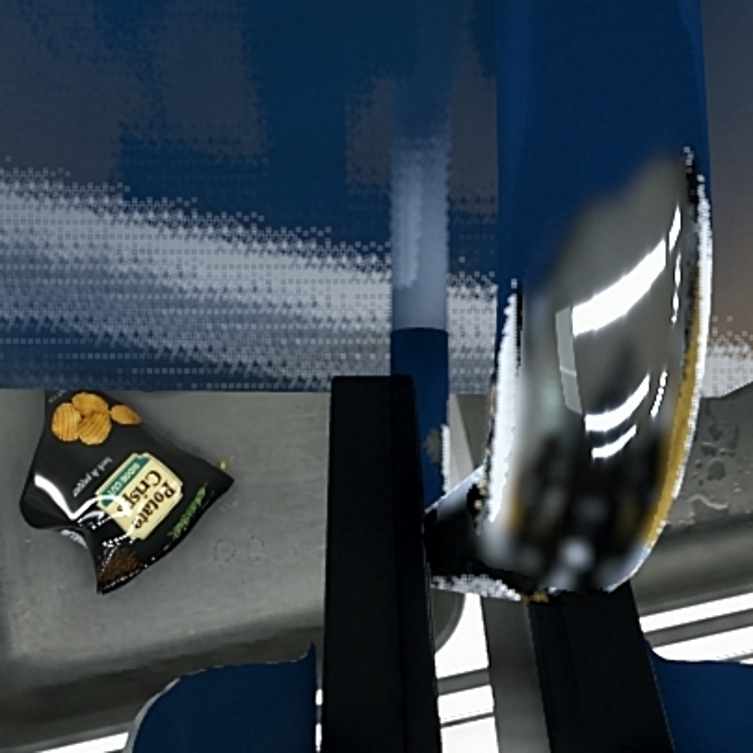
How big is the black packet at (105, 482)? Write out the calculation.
Real size: about 13.3 cm
Endpoints: (42, 425), (177, 546)
Size in pixels = sqrt((177 - 42)^2 + (546 - 425)^2) = 181 px
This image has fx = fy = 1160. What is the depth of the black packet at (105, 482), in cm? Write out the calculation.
Distance from the camera = focal length * real size / size in pixels = 1160 * 13.3 / 181 = 85.2 cm
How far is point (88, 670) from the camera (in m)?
0.851
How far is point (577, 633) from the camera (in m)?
0.073
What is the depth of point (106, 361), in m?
0.165
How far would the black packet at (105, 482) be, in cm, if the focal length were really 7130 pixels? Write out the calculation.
Distance from the camera = focal length * real size / size in pixels = 7130 * 13.3 / 181 = 523.9 cm
